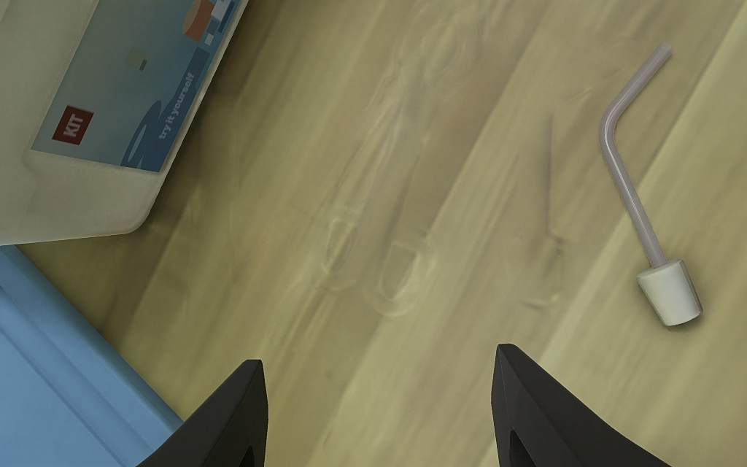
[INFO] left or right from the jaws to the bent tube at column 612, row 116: right
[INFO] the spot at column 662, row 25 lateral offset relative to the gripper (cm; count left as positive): -14.1
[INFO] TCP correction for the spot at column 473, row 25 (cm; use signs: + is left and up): [-5.5, +0.7]
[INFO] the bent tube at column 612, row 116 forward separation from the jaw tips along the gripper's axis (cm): 20.0
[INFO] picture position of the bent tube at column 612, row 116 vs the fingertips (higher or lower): higher
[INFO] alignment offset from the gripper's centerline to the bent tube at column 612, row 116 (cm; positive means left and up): [-11.6, -2.4]
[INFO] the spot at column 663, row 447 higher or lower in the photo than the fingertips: lower
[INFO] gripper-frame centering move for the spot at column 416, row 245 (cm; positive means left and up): [-2.4, -9.5]
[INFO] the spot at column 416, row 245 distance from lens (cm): 33.3
